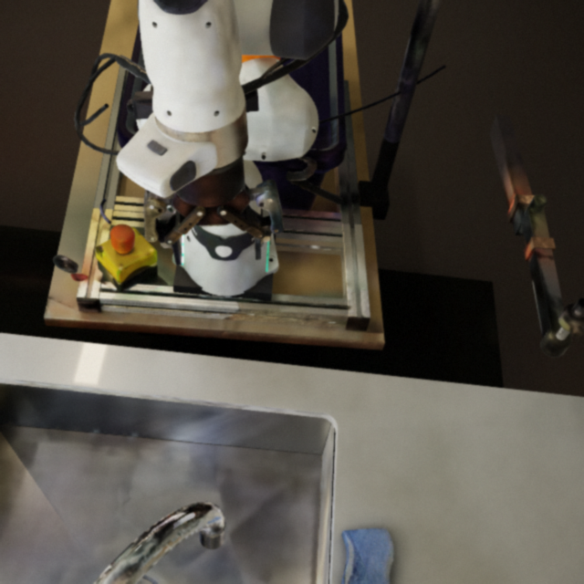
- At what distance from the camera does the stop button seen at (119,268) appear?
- About 130.0 cm
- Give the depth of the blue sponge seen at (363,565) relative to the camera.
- About 104.9 cm
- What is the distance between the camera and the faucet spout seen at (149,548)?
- About 68.4 cm
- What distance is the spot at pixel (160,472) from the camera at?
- About 129.8 cm
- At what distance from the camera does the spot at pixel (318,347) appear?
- About 229.9 cm
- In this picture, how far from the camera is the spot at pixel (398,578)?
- About 106.7 cm
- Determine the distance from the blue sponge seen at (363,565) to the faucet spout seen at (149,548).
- About 45.1 cm
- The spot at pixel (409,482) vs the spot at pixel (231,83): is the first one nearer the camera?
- No
